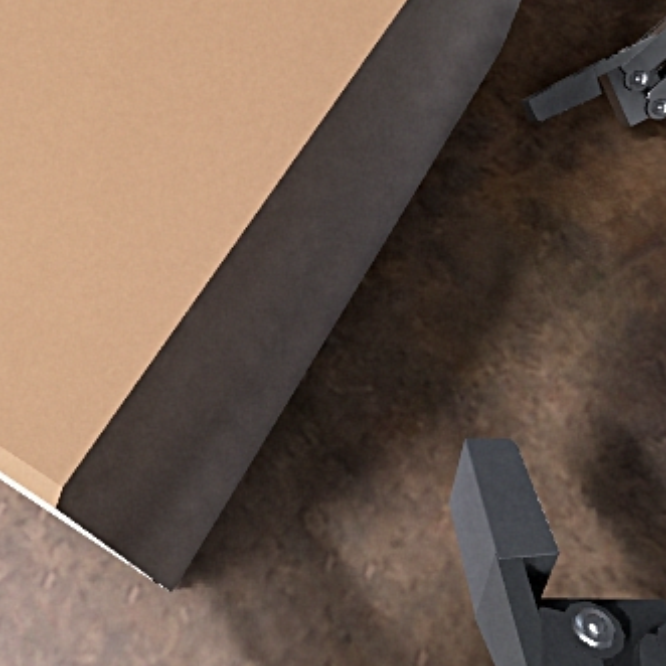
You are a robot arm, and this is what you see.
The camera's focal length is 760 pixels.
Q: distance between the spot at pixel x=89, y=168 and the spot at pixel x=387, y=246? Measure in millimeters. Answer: 140
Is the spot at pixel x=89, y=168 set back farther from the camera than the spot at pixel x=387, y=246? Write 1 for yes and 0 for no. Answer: 0
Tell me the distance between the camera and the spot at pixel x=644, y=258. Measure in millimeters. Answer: 227
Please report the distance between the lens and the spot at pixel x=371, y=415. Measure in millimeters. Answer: 202
